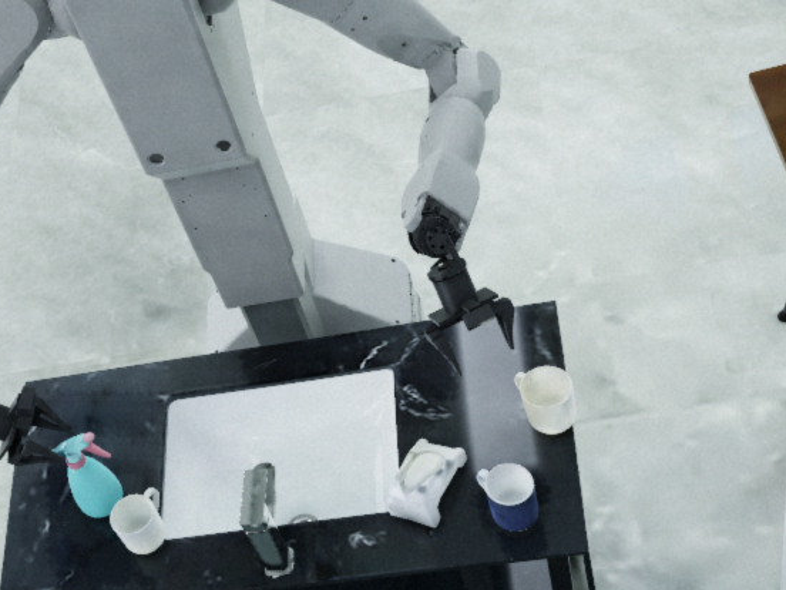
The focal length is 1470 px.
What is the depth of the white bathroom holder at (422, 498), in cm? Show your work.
Actual span ≈ 13.4 cm
Opposite edges: (408, 518), (440, 446)
Span in pixels = √((440 − 408)² + (518 − 446)²) = 79 px
Distance from the camera = focal length × actual span / span in pixels = 1470 × 13.4 / 79 = 249.3 cm
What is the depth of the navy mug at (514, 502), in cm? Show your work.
Actual span ≈ 11.3 cm
Opposite edges: (499, 464), (525, 528)
Span in pixels = √((525 − 499)² + (528 − 464)²) = 69 px
Distance from the camera = focal length × actual span / span in pixels = 1470 × 11.3 / 69 = 240.7 cm
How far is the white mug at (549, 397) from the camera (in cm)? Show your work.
Actual span ≈ 11.3 cm
Opposite edges: (538, 367), (561, 431)
Span in pixels = √((561 − 538)² + (431 − 367)²) = 68 px
Distance from the camera = focal length × actual span / span in pixels = 1470 × 11.3 / 68 = 244.3 cm
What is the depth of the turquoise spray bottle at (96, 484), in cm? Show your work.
Actual span ≈ 7.8 cm
Opposite edges: (75, 500), (113, 474)
Span in pixels = √((113 − 75)² + (500 − 474)²) = 46 px
Distance from the camera = focal length × actual span / span in pixels = 1470 × 7.8 / 46 = 249.3 cm
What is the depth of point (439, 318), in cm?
225.5
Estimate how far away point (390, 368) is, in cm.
260.7
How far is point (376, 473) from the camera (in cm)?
263.5
